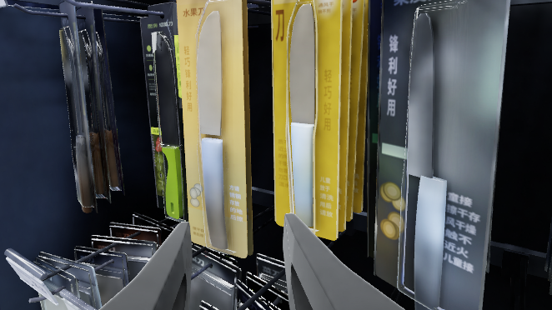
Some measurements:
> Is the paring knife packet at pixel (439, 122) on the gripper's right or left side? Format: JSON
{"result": "right"}
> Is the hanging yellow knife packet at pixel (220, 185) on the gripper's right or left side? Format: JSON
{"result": "left"}
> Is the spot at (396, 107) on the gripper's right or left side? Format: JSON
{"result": "right"}
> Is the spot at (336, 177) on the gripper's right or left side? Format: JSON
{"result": "right"}
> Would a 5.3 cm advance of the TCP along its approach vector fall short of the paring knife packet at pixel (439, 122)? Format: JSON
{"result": true}
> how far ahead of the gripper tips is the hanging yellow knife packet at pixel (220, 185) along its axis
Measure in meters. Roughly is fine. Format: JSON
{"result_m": 0.20}
